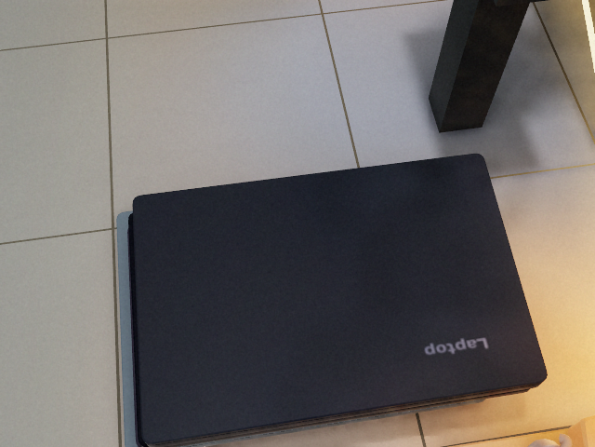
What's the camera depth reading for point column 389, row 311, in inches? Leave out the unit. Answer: 26.2
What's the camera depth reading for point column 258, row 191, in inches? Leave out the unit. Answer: 28.7
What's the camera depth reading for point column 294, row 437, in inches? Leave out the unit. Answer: 27.7
